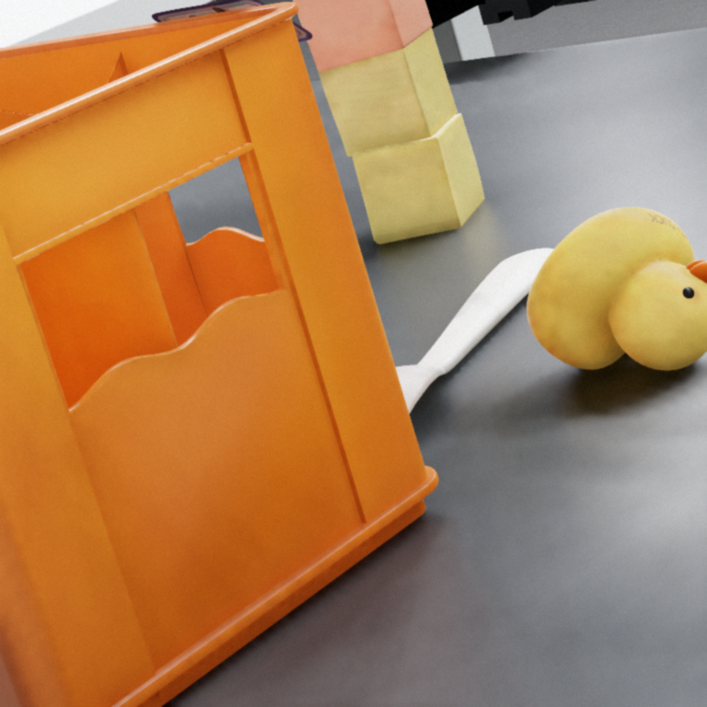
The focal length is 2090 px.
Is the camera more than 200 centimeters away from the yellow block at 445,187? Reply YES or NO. NO
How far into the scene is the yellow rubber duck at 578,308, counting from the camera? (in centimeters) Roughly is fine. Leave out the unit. 55
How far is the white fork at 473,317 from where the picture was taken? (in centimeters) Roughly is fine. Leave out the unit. 63
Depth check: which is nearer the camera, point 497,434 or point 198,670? point 198,670
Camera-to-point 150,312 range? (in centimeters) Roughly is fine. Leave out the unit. 45
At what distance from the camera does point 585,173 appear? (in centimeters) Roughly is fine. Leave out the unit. 78
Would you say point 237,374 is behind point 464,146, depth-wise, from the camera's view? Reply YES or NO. NO
